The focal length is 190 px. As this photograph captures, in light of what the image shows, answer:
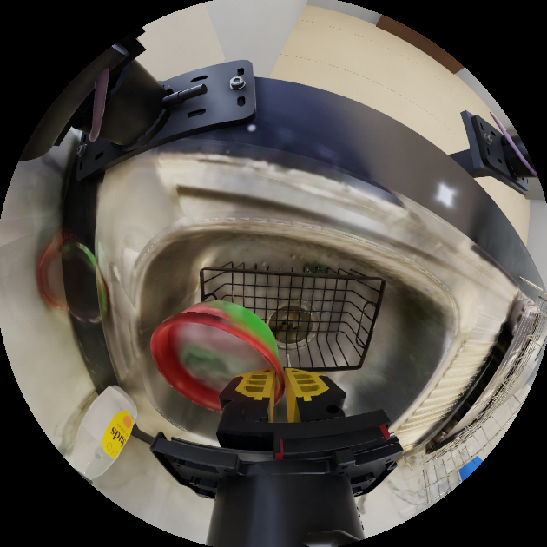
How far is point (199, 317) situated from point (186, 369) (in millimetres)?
90

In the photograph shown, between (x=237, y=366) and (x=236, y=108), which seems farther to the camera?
(x=237, y=366)

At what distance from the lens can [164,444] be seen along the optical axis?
42 mm

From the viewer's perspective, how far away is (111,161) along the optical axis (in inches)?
4.32

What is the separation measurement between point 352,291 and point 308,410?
30.0 centimetres

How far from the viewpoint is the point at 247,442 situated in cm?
5.9

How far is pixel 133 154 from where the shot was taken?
0.114m

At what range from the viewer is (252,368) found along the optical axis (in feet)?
0.487

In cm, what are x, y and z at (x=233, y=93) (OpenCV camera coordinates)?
(-3.1, -13.5, 9.8)

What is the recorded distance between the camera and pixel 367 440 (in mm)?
46

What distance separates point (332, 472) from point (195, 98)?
0.229 meters

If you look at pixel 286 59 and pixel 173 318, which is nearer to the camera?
pixel 173 318

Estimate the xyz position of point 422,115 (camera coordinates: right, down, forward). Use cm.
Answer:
(103.2, -110.5, 72.2)

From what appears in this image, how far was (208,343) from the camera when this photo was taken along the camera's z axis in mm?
145

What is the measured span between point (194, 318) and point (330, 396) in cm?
9.1

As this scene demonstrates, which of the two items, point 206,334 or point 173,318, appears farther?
point 206,334

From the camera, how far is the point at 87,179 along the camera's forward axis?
0.117 metres
